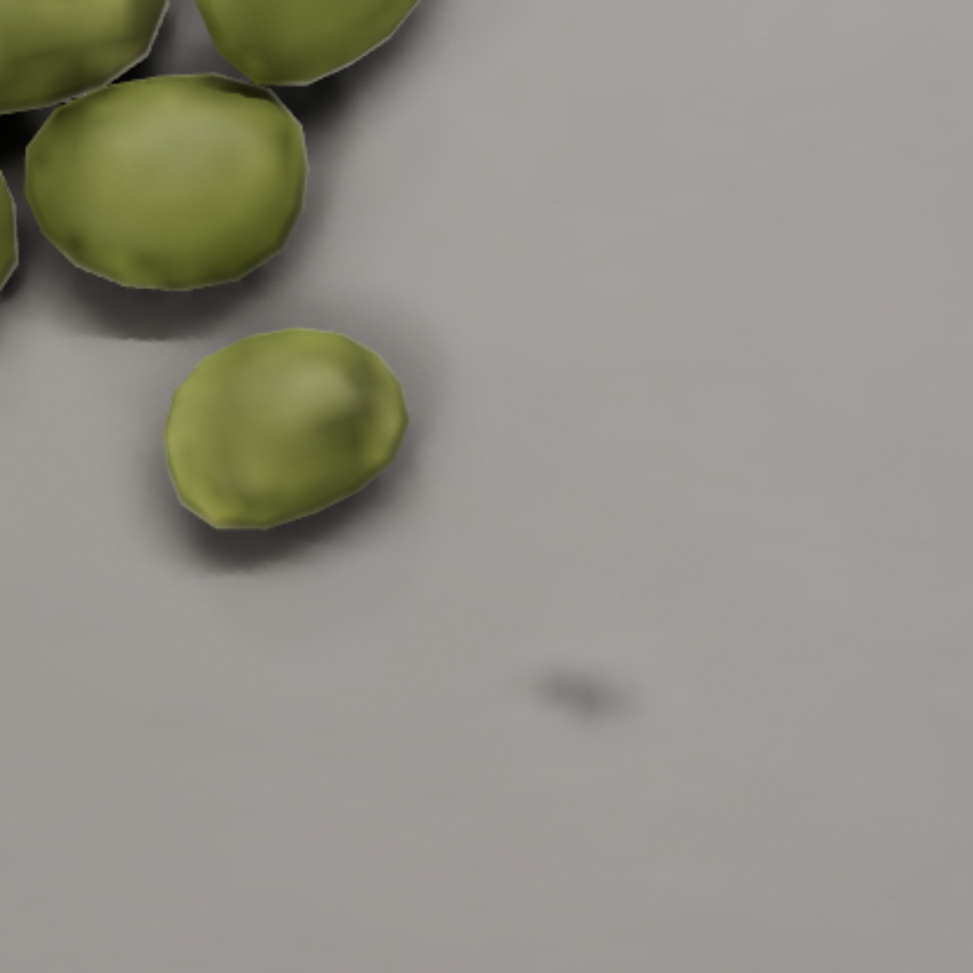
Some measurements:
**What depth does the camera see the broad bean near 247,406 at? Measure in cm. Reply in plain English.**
The camera is 19.1 centimeters from the broad bean near 247,406.

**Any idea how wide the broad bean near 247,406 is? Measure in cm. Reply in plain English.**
Probably around 1.9 centimeters.

